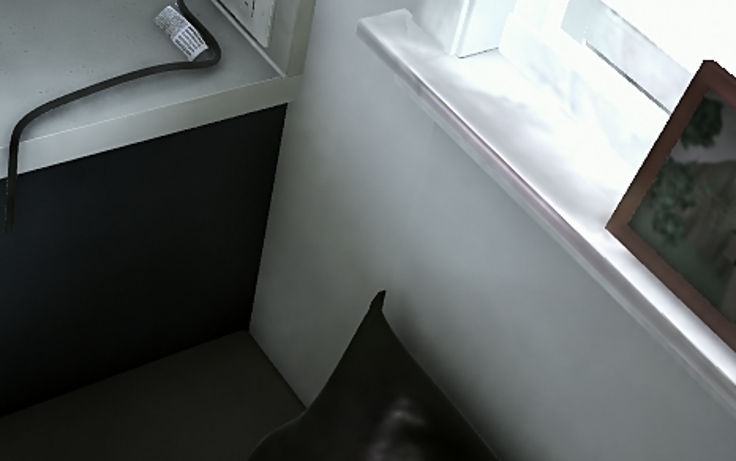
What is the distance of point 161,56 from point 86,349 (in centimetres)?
35.0

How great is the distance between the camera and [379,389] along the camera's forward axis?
3.933 feet

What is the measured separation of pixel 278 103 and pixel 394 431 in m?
0.366

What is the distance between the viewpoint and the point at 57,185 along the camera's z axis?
1.234m

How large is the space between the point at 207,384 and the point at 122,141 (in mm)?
377

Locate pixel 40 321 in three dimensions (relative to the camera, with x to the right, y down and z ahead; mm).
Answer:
(-341, 95, 1348)

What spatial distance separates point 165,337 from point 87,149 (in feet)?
1.142

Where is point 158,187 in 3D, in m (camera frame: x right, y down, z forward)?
(-0.213, -0.044, 1.319)

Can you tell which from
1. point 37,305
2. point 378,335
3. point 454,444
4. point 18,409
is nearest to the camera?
point 454,444

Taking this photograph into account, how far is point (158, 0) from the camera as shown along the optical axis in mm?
1356

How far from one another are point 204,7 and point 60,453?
50.0cm

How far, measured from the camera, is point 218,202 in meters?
1.391

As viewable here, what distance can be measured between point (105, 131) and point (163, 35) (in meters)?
0.154

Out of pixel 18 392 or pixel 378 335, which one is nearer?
pixel 378 335

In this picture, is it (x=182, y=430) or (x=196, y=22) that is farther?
(x=182, y=430)

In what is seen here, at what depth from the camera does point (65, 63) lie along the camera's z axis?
1250 mm

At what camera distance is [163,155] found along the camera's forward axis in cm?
129.2

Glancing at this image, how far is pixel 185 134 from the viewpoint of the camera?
50.83 inches

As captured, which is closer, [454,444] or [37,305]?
[454,444]

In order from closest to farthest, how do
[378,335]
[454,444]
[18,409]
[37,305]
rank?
[454,444]
[378,335]
[37,305]
[18,409]

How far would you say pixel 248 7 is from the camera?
4.273 ft

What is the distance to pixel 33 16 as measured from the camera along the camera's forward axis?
1.297 metres

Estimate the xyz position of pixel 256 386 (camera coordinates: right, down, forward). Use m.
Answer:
(-0.129, 0.181, 1.509)
